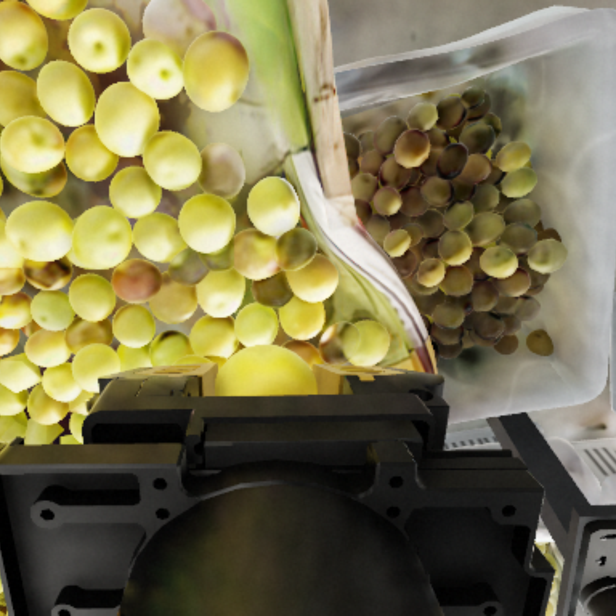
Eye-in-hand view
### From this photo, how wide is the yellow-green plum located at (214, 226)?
3.9 centimetres

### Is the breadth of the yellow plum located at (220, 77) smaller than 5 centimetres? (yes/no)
Yes

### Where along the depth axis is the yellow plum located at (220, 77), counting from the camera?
25.1 centimetres

